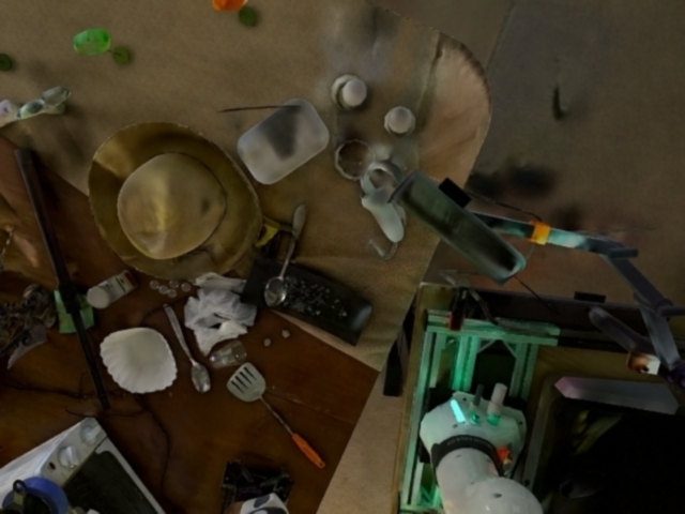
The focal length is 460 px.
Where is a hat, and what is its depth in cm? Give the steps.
Location: (181, 226)
Edge pixels: (107, 139), (235, 267)
Size in the image = √((235 - 107)² + (267 - 139)²) = 181 px
True size ≈ 33.2 cm
Depth = focal length × true size / size in the image = 460 × 33.2 / 181 = 84.4 cm
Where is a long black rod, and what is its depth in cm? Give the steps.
Location: (72, 297)
Edge pixels: (23, 148), (93, 358)
Size in the image = √((93 - 23)² + (358 - 148)²) = 221 px
True size ≈ 44.3 cm
Depth = focal length × true size / size in the image = 460 × 44.3 / 221 = 92.2 cm
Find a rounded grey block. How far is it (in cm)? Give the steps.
Location: (298, 138)
Edge pixels: (237, 151), (311, 104)
Size in the image = √((311 - 237)² + (151 - 104)²) = 88 px
True size ≈ 15.5 cm
Depth = focal length × true size / size in the image = 460 × 15.5 / 88 = 81.0 cm
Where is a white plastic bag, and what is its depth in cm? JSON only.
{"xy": [218, 301], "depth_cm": 95.4}
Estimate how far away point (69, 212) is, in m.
0.96
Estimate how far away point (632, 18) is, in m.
1.52
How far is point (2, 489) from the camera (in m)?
0.88
